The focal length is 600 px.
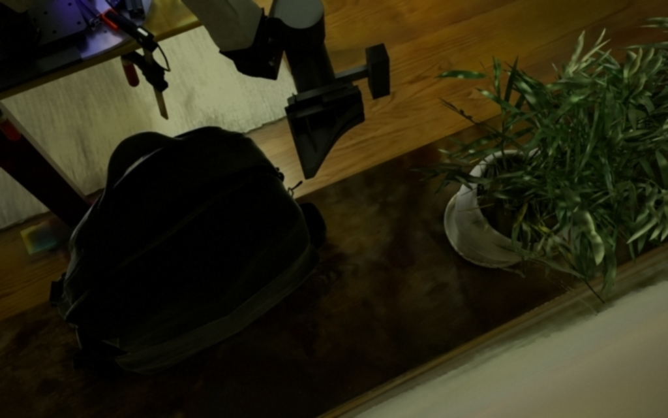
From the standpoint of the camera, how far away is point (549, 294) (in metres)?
1.04

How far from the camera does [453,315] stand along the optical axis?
1.01m

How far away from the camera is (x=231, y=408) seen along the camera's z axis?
935 millimetres

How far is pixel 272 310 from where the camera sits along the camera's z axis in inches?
39.01

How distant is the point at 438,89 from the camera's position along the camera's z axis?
80.77 inches

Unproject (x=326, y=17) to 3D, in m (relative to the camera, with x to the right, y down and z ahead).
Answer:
(-0.027, -0.678, 2.107)

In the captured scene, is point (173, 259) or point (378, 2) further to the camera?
point (378, 2)

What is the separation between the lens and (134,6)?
39.07 inches

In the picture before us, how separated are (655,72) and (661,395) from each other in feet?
2.60

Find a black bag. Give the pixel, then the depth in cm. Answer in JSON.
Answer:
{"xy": [178, 268], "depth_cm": 61.2}

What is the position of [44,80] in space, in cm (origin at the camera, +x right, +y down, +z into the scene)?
(-47.6, -21.0, 97.7)

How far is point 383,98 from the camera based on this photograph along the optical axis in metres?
2.02

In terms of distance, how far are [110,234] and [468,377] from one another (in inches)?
16.32

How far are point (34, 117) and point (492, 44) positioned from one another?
5.131 feet

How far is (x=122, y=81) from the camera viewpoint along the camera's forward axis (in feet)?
6.37

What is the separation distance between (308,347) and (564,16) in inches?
70.38

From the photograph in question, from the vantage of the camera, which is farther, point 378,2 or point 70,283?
point 378,2

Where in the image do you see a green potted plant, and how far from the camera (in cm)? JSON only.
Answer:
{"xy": [519, 220], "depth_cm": 78.4}

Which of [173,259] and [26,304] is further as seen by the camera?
[26,304]
